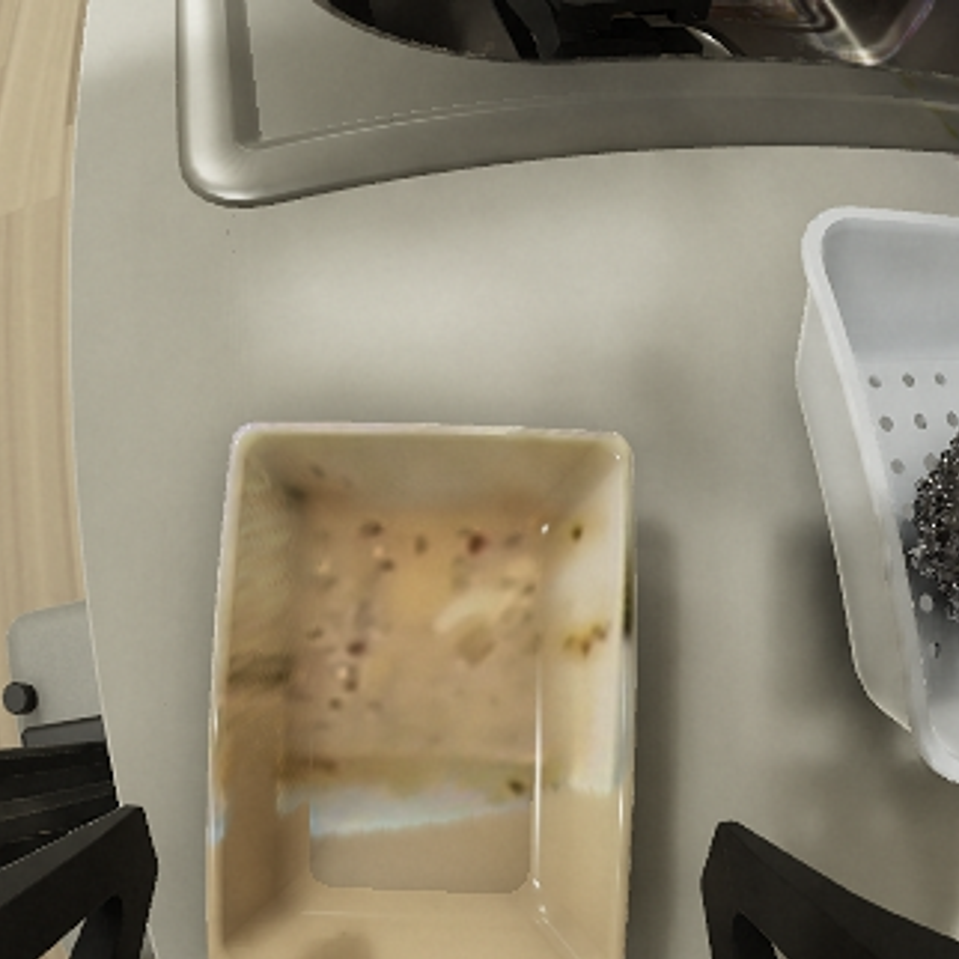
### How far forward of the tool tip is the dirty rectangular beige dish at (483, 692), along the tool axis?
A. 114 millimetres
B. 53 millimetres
B

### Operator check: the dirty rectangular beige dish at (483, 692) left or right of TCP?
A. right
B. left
A

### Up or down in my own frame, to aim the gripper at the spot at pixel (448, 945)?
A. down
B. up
A

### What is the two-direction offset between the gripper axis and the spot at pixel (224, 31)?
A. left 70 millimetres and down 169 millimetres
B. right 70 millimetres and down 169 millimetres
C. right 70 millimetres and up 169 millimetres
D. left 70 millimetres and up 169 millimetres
D

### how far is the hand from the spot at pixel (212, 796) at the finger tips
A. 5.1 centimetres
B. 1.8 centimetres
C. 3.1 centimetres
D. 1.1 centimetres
A

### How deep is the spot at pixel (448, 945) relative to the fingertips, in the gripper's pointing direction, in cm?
1.7 centimetres

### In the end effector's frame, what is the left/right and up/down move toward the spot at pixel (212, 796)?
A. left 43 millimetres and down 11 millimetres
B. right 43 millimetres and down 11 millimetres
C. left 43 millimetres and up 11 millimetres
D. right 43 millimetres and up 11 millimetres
A

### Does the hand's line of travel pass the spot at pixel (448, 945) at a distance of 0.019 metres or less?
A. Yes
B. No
B

